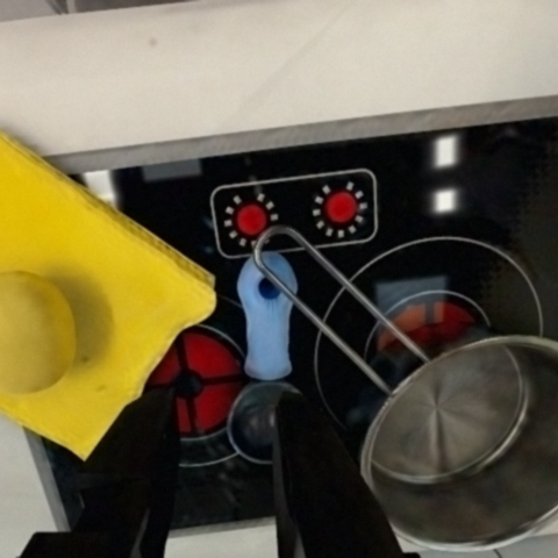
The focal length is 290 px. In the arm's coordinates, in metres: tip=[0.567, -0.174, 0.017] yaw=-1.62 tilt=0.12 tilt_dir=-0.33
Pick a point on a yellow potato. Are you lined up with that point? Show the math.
Yellow potato: at (15, 356)
Where the gripper would land: (228, 350)
Gap right in the picture ≈ -0.064 m
Gap up in the picture ≈ 0.019 m (as if seen from straight overhead; perspective puts the point's pixel below the landing spot)
Picture right, in the arm's axes = (cos(yaw), sin(yaw)) = (cos(-1.62), sin(-1.62)) = (-0.049, -0.999)
Picture up, in the arm's axes = (-sin(yaw), cos(yaw)) = (0.999, -0.049)
Move = gap right * picture right + gap up * picture up = -0.064 * (-0.049, -0.999) + 0.019 * (0.999, -0.049) = (0.022, 0.063) m
Goal = tip + move = (0.567, -0.174) + (0.022, 0.063) = (0.589, -0.111) m
Distance to move = sqrt(0.022^2 + 0.063^2) = 0.067 m
Lined up (within 0.02 m)? 0.067 >= 0.02, so no
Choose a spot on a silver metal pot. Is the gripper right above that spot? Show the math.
Silver metal pot: at (443, 481)
Where the gripper would land: (228, 350)
Gap right in the picture ≈ 0.110 m
Gap up in the picture ≈ -0.074 m
Picture right, in the arm's axes = (cos(yaw), sin(yaw)) = (cos(-1.62), sin(-1.62)) = (-0.049, -0.999)
Picture up, in the arm's axes = (-sin(yaw), cos(yaw)) = (0.999, -0.049)
Move = gap right * picture right + gap up * picture up = 0.110 * (-0.049, -0.999) + (-0.074) * (0.999, -0.049) = (-0.079, -0.106) m
Goal = tip + move = (0.567, -0.174) + (-0.079, -0.106) = (0.488, -0.280) m
Distance to move = sqrt((-0.079)^2 + (-0.106)^2) = 0.132 m
Lined up (within 0.02 m)? 0.132 >= 0.02, so no
